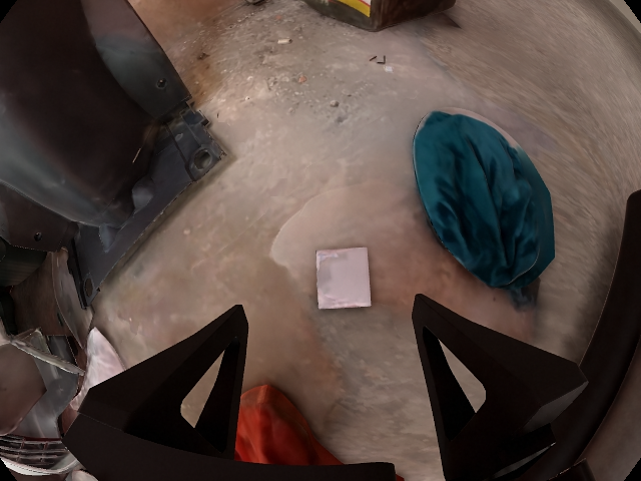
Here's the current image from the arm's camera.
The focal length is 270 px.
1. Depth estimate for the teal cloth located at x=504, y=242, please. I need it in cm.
22.3cm
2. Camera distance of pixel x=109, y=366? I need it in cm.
24.6cm
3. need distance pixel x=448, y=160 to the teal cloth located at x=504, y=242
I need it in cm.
10.1cm
